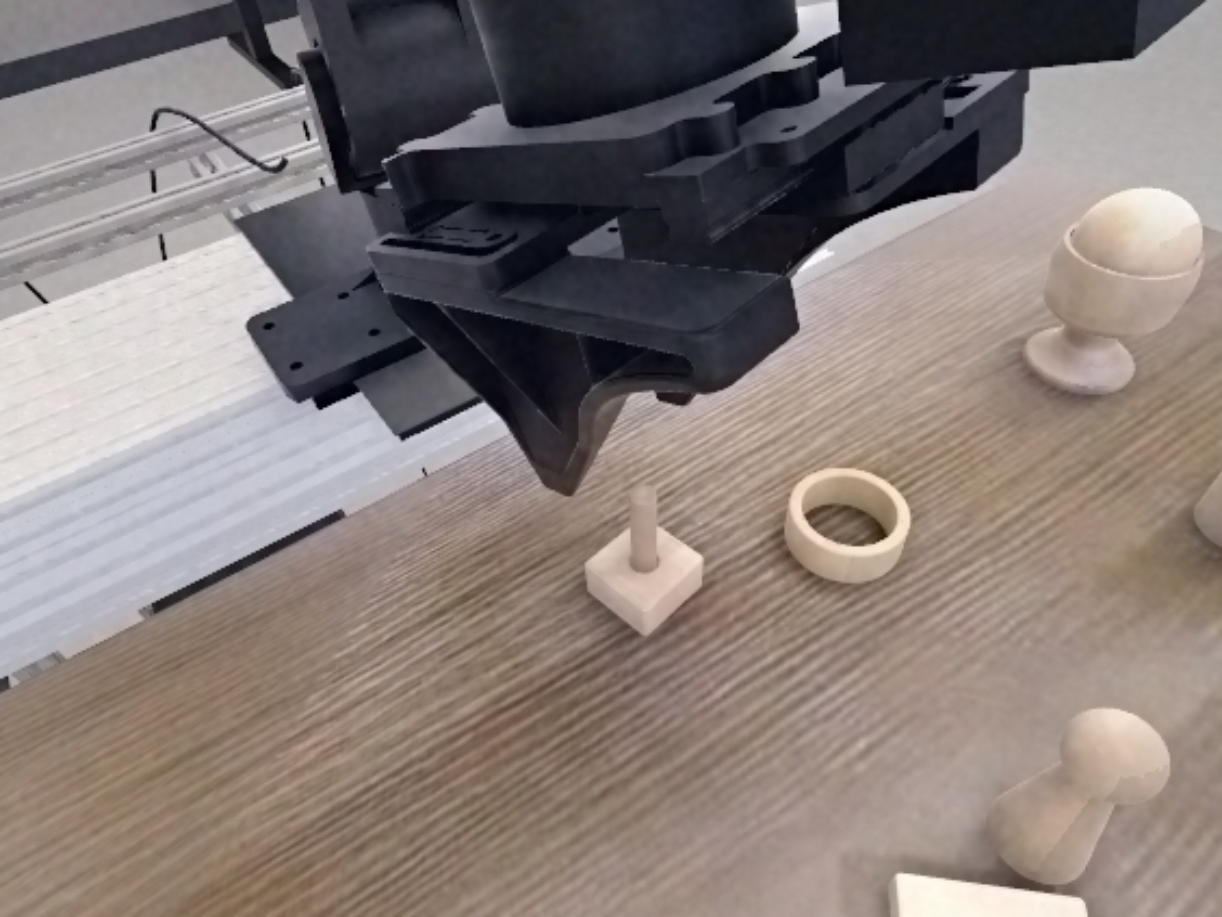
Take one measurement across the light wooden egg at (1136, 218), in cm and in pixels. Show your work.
True size ≈ 3.2 cm
Edge pixels: (1136, 188), (1136, 274)
Size in pixels = 274 - 188 = 86 px
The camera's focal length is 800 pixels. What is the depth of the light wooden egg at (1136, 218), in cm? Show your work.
Distance = focal length * true size / size in pixels = 800 * 3.2 / 86 = 29.8 cm
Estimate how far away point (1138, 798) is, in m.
0.172
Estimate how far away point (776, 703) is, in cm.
24.9
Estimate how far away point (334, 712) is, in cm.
26.0
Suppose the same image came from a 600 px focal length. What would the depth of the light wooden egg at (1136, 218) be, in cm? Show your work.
Distance = focal length * true size / size in pixels = 600 * 3.2 / 86 = 22.3 cm
